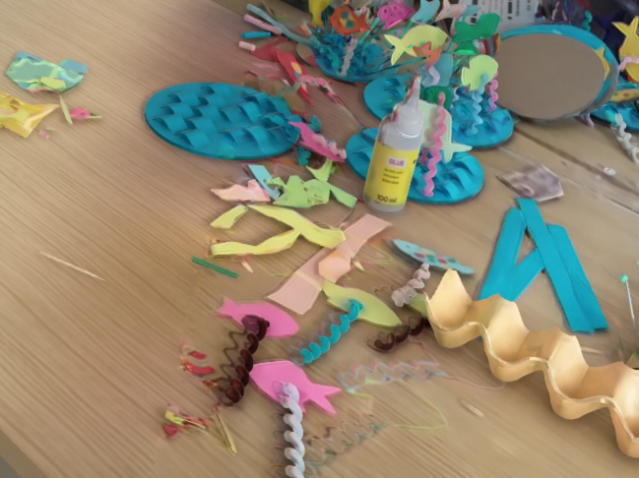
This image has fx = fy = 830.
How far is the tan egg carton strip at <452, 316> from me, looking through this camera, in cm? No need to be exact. 64
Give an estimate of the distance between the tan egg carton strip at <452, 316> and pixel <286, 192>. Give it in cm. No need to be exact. 20
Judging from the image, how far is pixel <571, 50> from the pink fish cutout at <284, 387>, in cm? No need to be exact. 67
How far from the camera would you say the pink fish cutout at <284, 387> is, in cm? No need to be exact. 55
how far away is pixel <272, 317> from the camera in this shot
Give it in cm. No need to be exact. 62
